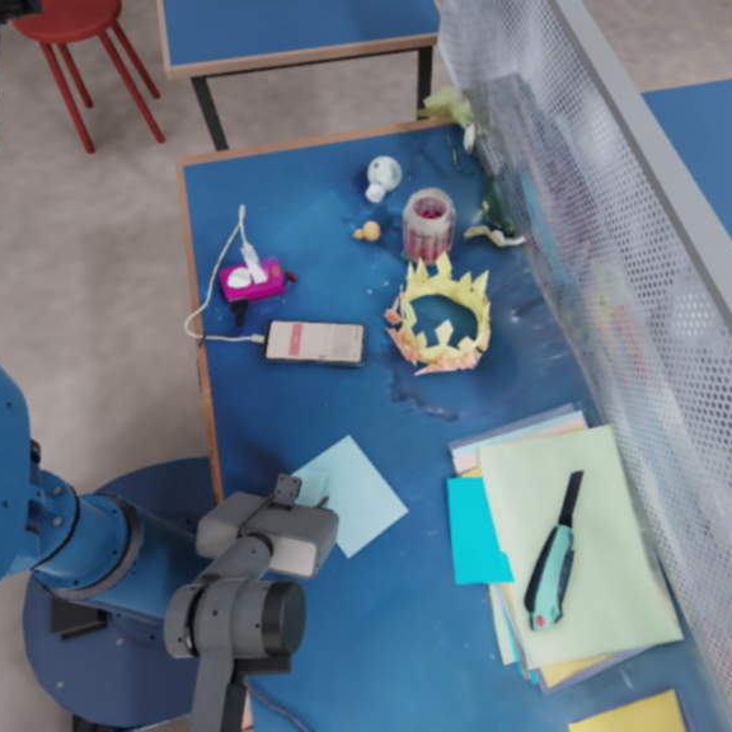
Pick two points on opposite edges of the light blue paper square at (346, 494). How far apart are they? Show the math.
Actual span: about 14.8 cm
Edge pixels: (317, 456), (378, 534)
Span in pixels = sqrt((378 - 317)^2 + (534 - 456)^2) = 99 px
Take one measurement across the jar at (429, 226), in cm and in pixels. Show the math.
Actual span: about 13.3 cm
Edge pixels: (429, 188), (429, 266)
Span in pixels = 266 - 188 = 78 px
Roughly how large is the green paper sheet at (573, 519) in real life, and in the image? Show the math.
Actual span: about 30.3 cm
Edge pixels: (554, 436), (606, 654)
Span in pixels = sqrt((606 - 554)^2 + (654 - 436)^2) = 224 px
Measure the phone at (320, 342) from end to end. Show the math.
Actual span: about 16.0 cm
Edge pixels: (264, 340), (363, 344)
Span in pixels = sqrt((363 - 264)^2 + (344 - 340)^2) = 99 px
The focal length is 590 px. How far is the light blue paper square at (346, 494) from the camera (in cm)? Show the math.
Depth = focal length * actual span / span in pixels = 590 * 14.8 / 99 = 88.2 cm
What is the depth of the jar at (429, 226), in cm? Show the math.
Depth = focal length * actual span / span in pixels = 590 * 13.3 / 78 = 100.6 cm
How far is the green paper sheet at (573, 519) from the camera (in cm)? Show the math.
Depth = focal length * actual span / span in pixels = 590 * 30.3 / 224 = 79.8 cm
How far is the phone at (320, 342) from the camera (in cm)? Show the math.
Depth = focal length * actual span / span in pixels = 590 * 16.0 / 99 = 95.4 cm
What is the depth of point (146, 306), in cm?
184.7
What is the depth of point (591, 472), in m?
0.883
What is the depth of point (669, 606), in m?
0.801
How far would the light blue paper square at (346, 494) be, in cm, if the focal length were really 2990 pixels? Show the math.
Depth = focal length * actual span / span in pixels = 2990 * 14.8 / 99 = 447.0 cm
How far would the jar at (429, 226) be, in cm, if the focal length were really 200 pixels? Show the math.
Depth = focal length * actual span / span in pixels = 200 * 13.3 / 78 = 34.1 cm
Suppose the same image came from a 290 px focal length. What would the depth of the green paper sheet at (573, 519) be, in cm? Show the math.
Depth = focal length * actual span / span in pixels = 290 * 30.3 / 224 = 39.2 cm
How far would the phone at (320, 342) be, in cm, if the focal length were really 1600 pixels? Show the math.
Depth = focal length * actual span / span in pixels = 1600 * 16.0 / 99 = 258.6 cm
